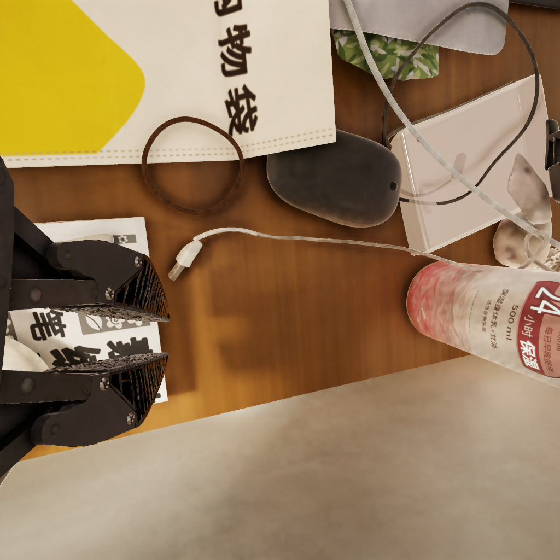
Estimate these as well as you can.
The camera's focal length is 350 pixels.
Q: Give me the range from the camera to the white usb cable at (189, 248).
A: About 22.8 centimetres.
Q: How much is the distance from the white usb cable at (189, 248) to the brown elastic band at (156, 193)?
A: About 4.1 centimetres.
Q: Estimate the distance between the camera and the dark grey mouse at (365, 175).
A: About 23.7 centimetres.
Q: Pick the farther one: the brown elastic band at (156, 193) or point (64, 228).
A: The brown elastic band at (156, 193).
Q: Which object lies further away from the lens, point (259, 543) or point (193, 17)?
A: Point (193, 17).
Q: For this image, is point (280, 155) less than 10 centimetres away from the camera? (Y/N)
A: N.
Q: What's the camera depth reading for point (222, 315)?
A: About 25.5 centimetres.
